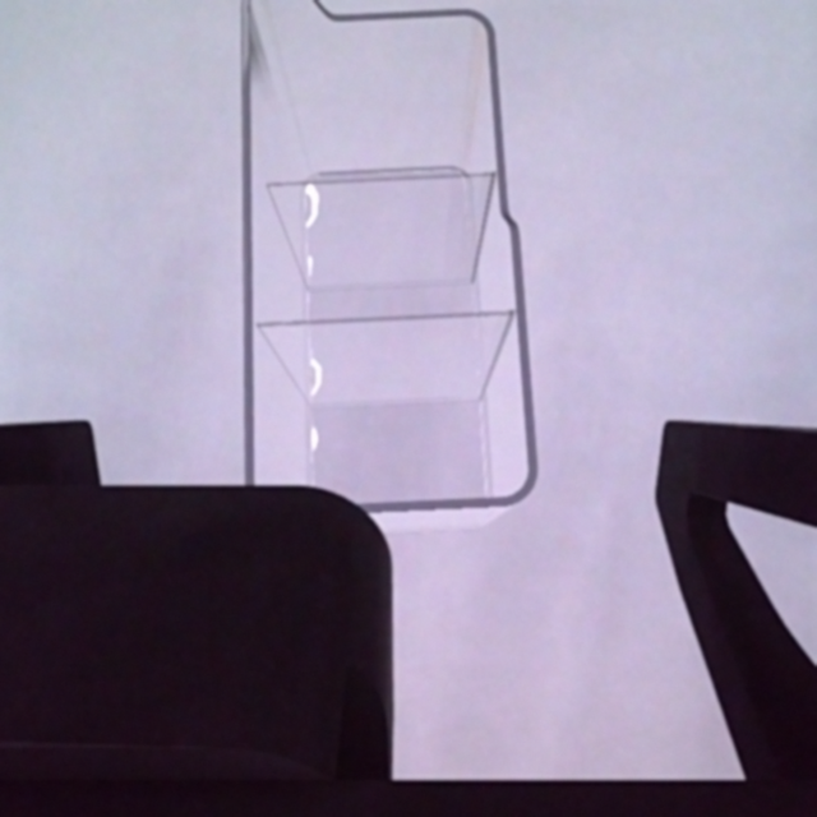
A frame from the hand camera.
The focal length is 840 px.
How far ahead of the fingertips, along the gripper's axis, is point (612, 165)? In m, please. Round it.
~0.19 m

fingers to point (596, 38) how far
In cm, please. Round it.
~24 cm

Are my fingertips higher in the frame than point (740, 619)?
Yes

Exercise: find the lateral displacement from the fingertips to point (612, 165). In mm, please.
Right: 77 mm

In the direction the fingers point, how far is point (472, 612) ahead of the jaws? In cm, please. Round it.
~10 cm

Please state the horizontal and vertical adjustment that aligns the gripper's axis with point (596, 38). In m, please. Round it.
Right: 0.07 m, up: 0.07 m

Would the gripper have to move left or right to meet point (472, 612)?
Right

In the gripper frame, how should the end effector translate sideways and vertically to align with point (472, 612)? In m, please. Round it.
Right: 0.03 m, down: 0.10 m

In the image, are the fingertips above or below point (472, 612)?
Above

